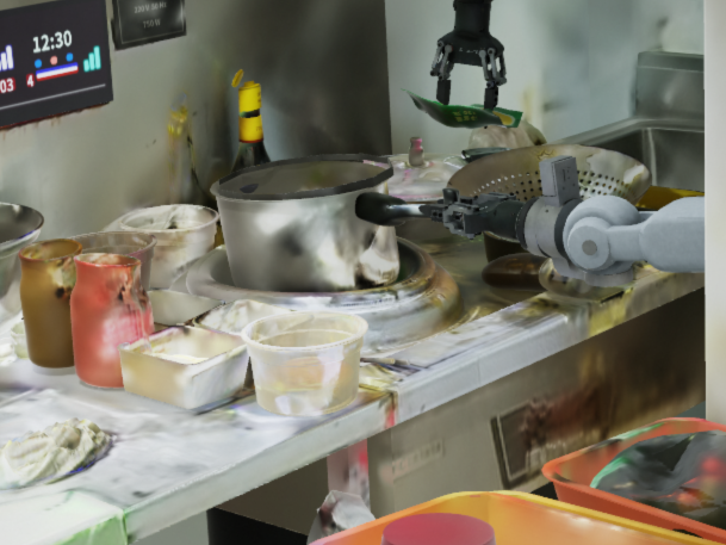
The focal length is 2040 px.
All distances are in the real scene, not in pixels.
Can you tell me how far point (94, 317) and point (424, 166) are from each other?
3.158 ft

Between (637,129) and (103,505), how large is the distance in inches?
74.12

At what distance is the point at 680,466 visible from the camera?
4.728 ft

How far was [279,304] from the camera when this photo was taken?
268.2 cm

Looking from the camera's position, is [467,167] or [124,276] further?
[467,167]

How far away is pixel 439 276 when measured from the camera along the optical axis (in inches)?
112.60

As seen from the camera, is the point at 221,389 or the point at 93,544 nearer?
the point at 93,544

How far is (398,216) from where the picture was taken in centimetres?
267.0

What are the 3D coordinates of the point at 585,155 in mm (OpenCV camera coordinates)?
(341, -179, 3125)

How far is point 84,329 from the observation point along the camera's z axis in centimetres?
244.2

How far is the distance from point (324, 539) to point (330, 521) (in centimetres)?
108.5

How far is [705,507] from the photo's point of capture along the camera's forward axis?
135.7 cm

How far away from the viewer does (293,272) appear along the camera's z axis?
271.5cm

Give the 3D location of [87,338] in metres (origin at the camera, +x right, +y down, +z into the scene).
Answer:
(-0.328, 0.078, 2.442)

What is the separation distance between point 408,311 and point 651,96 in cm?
124.8

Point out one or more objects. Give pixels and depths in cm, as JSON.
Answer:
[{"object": "cooking pot", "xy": [352, 242], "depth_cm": 271.8}]

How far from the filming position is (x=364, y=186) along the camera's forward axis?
107.01 inches
